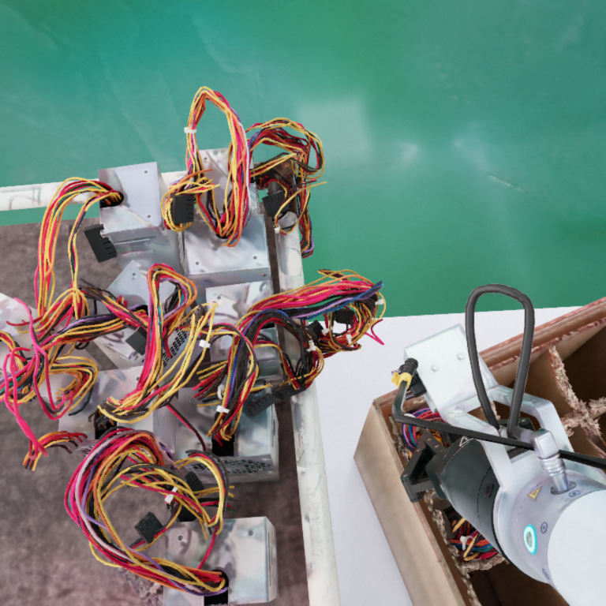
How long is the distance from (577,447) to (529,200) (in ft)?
3.924

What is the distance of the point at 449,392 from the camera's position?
0.406 m

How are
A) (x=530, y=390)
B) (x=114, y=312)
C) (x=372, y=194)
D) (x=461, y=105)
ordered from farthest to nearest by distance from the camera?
(x=461, y=105)
(x=372, y=194)
(x=530, y=390)
(x=114, y=312)

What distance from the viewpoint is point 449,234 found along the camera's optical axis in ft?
5.369

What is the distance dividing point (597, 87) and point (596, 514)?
193.9 cm

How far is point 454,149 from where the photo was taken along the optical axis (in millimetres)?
1759

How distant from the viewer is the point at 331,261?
160.9 centimetres

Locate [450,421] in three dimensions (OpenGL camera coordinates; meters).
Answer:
(0.097, -0.078, -0.383)

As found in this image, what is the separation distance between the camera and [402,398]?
1.153ft

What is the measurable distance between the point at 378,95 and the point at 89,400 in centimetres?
159.3

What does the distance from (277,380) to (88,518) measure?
0.236 metres

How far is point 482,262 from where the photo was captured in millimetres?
1598

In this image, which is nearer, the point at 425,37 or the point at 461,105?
the point at 461,105

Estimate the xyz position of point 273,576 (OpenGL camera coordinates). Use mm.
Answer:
(-27, -248, -532)

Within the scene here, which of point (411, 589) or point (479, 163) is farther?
point (479, 163)

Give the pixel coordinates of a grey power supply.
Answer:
(272, 202)

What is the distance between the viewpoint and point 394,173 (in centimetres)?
172.7

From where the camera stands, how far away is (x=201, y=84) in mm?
1891
